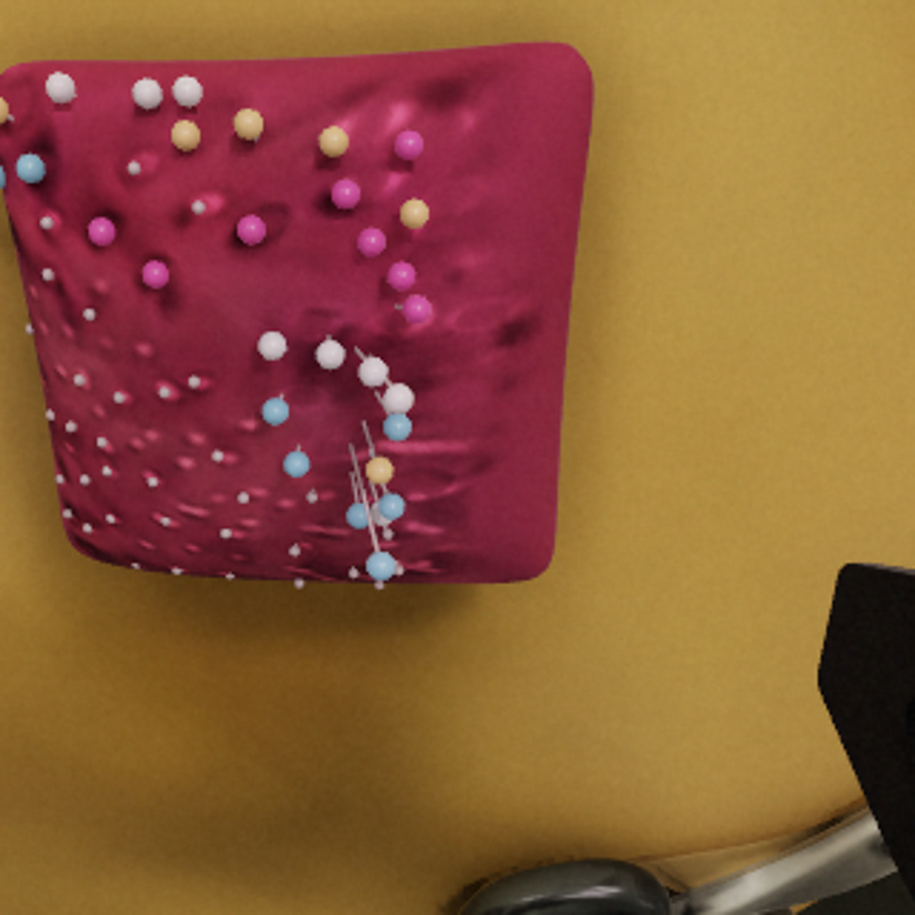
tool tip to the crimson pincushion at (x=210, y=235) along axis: 42 millimetres
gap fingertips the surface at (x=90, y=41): 101 millimetres
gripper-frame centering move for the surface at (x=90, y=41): 41 millimetres left and 58 millimetres up
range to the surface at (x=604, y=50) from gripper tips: 99 millimetres
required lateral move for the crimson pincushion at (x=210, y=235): left
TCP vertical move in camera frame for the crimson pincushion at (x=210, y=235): up
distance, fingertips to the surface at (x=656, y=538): 117 millimetres
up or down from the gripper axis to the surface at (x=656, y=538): down
